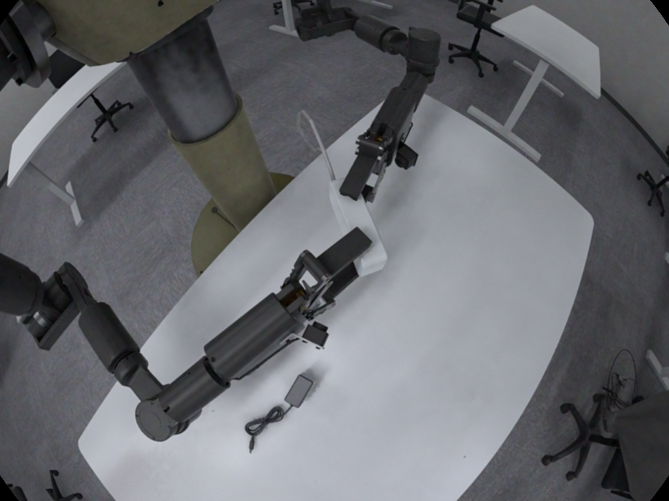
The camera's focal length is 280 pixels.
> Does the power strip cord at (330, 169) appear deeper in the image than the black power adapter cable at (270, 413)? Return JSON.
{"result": false}
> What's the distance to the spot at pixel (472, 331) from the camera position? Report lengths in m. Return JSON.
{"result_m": 0.505}
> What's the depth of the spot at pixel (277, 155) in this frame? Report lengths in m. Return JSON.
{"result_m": 1.593}
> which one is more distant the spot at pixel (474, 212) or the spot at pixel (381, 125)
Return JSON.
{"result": "spot at pixel (474, 212)"}
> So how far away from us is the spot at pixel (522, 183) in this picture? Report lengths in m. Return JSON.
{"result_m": 0.629}
